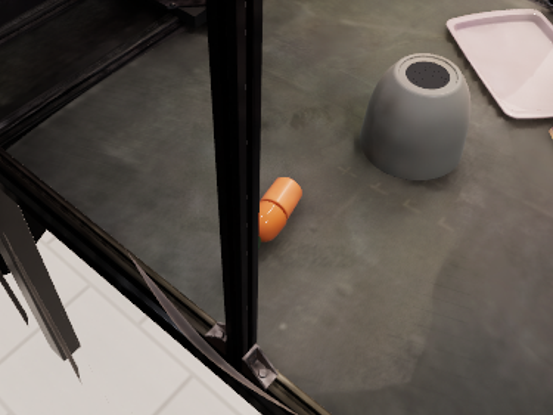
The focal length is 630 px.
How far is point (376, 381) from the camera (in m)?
0.578
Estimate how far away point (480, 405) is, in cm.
56.1
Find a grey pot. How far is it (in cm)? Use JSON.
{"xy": [431, 92], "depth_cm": 67.8}
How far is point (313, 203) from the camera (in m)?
0.719
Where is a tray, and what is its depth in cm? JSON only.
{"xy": [500, 50], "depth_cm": 89.1}
